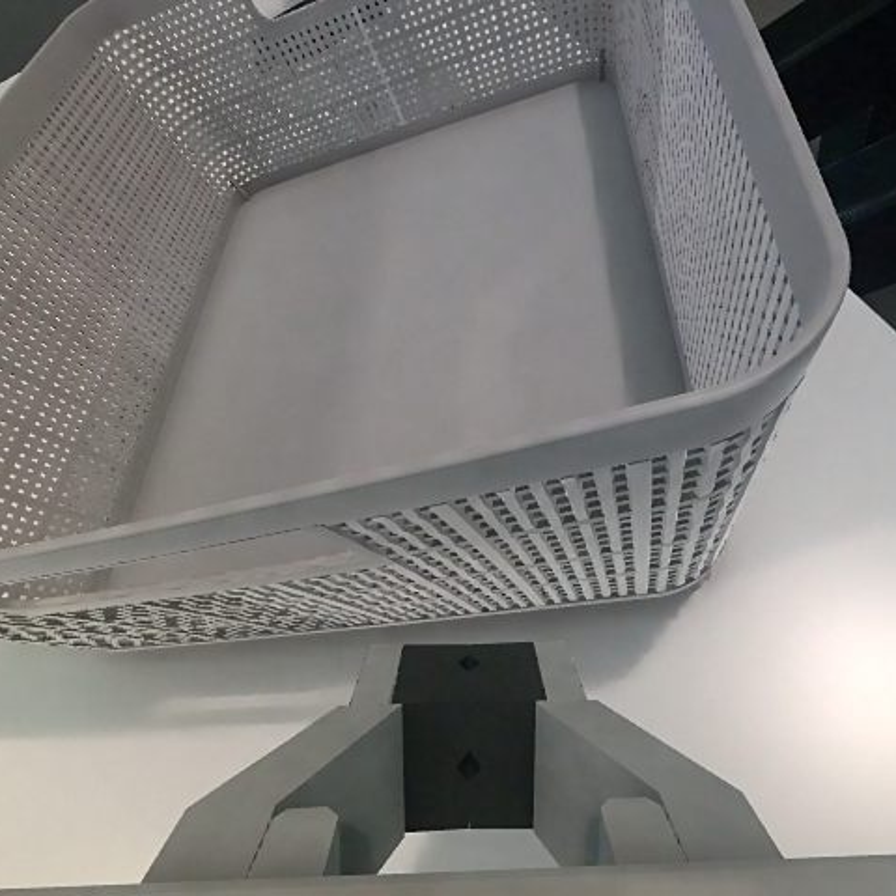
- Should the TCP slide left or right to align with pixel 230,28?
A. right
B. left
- B.
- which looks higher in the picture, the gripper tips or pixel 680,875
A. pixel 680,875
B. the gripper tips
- B.
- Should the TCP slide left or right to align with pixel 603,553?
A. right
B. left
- A.
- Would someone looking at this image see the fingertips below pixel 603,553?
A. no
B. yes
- B.
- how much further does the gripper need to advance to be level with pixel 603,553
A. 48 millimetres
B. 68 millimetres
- A.
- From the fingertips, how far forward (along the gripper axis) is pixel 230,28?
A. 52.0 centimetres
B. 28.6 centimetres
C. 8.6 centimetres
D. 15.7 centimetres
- B.
